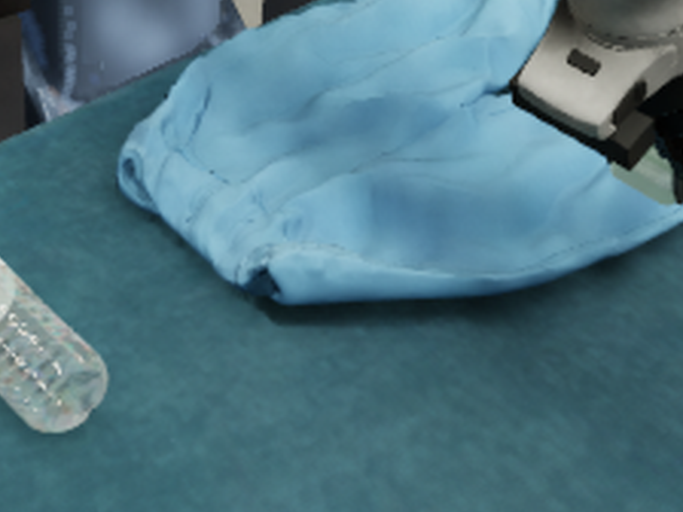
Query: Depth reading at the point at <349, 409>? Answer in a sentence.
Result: It's roughly 4.1 feet from the lens.
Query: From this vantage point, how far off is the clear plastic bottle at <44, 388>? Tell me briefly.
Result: Somewhere near 3.8 feet.
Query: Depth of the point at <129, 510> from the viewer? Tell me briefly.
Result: Depth: 3.8 feet.
